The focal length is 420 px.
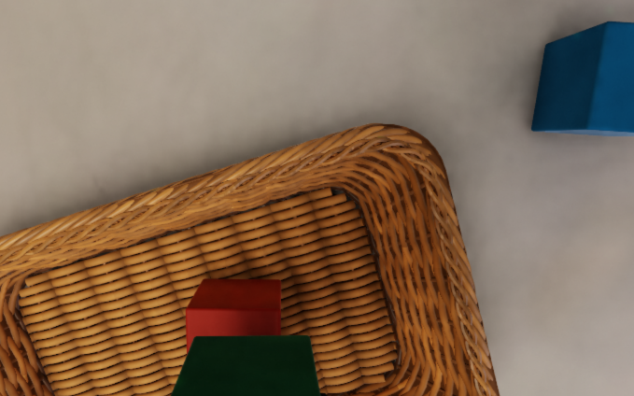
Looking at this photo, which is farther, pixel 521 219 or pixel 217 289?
pixel 521 219

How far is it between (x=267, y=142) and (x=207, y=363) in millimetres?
146

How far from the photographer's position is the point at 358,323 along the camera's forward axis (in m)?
0.273

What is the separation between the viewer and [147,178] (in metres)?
0.259

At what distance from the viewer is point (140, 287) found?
25.7cm

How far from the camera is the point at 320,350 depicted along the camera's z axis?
0.274 metres

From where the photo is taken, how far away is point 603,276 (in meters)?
0.291

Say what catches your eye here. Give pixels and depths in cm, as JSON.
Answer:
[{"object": "blue block", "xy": [604, 78], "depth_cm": 22.2}]

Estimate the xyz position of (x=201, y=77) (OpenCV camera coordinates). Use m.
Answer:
(-0.071, -0.073, 0.254)

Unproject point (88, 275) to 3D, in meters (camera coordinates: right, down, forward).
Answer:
(-0.147, 0.050, 0.256)

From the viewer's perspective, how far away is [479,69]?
26.7cm

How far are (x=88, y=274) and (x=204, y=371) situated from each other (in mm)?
151

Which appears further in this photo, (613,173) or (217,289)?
(613,173)

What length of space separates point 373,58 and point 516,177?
0.115m

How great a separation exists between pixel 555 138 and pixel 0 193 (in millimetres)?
347

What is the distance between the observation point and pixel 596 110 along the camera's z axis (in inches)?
8.82

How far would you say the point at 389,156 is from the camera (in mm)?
222
